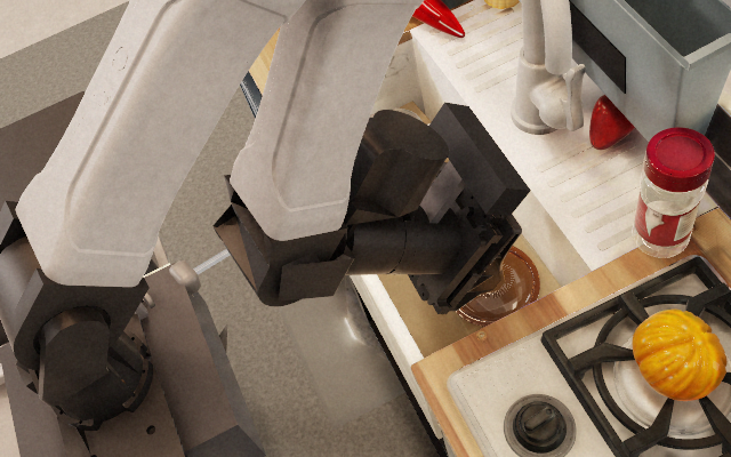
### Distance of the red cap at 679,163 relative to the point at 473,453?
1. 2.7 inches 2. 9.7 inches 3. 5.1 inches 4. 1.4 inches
2

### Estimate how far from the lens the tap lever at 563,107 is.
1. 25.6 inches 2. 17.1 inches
1

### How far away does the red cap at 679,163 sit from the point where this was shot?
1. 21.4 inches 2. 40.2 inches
1

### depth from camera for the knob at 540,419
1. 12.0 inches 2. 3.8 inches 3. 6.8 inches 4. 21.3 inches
4

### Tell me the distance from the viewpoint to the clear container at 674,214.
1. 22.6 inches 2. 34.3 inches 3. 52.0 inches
1

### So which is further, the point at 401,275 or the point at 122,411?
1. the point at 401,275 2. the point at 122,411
1

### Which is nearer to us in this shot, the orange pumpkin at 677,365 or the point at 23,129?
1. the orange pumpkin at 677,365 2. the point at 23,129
1

